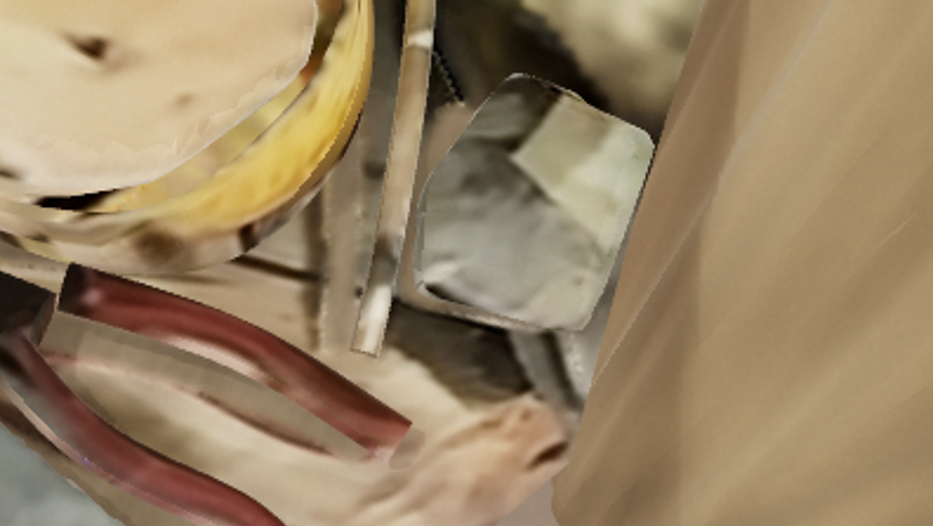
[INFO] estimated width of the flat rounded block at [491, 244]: 6.7 cm
